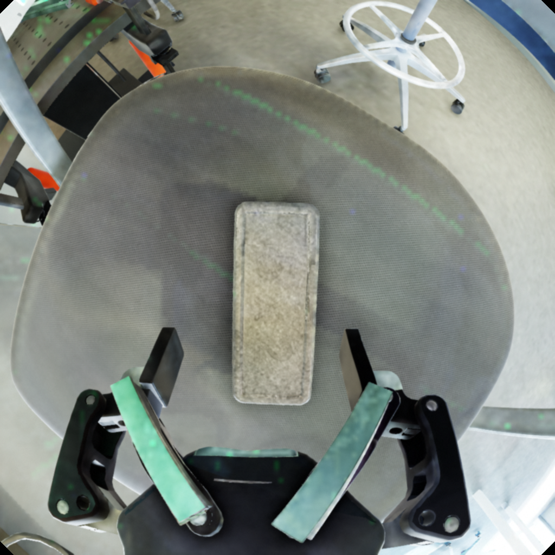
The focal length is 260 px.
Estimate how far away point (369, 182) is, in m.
0.188
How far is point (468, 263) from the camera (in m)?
0.180
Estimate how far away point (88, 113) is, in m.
0.258
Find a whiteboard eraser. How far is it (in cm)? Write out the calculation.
Pixel: (265, 328)
Endpoints: (233, 302), (316, 304)
Span in pixels = sqrt((316 - 233)**2 + (304 - 302)**2) = 83 px
Real span ~ 5.0 cm
Distance from the camera = focal length * real span / span in pixels = 260 * 5.0 / 83 = 15.7 cm
